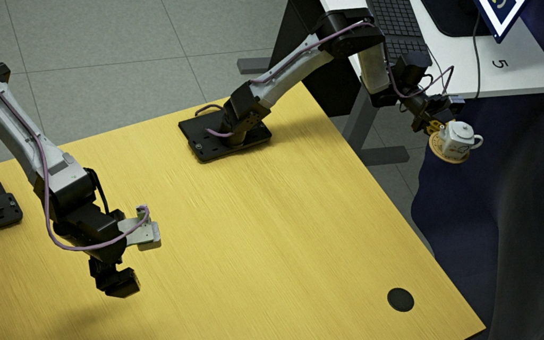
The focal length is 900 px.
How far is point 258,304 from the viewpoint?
1.852m

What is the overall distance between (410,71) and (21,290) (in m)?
1.009

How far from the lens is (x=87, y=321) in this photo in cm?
174.1

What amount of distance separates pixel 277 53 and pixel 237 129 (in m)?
1.242

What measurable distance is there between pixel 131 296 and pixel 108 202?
239 millimetres

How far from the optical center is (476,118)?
3042mm

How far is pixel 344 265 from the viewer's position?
6.448ft

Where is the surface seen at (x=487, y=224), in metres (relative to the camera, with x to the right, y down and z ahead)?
(0.765, 0.193, 3.171)

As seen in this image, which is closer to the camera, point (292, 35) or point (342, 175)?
point (342, 175)

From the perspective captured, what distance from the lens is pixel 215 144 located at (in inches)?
82.08

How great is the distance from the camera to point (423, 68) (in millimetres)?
2104

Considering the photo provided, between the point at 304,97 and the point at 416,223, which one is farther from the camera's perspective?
the point at 416,223

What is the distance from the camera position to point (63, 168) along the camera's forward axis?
1.429 meters

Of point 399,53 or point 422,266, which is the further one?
point 399,53

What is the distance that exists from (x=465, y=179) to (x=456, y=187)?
0.051 metres

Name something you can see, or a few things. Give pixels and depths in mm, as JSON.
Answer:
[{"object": "round cork coaster", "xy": [434, 145], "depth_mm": 2078}, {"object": "white teapot", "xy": [459, 143], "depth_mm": 2017}]

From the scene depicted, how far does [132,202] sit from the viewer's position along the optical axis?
1.950 meters

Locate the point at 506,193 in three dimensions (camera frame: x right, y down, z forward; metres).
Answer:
(0.726, 0.072, 2.777)
